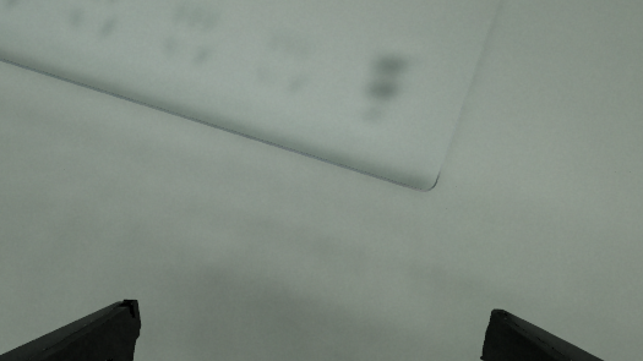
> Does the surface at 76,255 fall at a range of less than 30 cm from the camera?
yes
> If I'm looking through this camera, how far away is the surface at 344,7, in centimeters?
About 15.2 cm from the camera.
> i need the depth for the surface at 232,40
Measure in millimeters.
The surface at 232,40 sits about 152 mm away.
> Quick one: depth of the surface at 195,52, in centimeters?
Somewhere near 15.2 cm.
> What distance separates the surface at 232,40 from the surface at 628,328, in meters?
Roughly 0.220 m.
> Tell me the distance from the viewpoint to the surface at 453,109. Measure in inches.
Roughly 6.2 in.
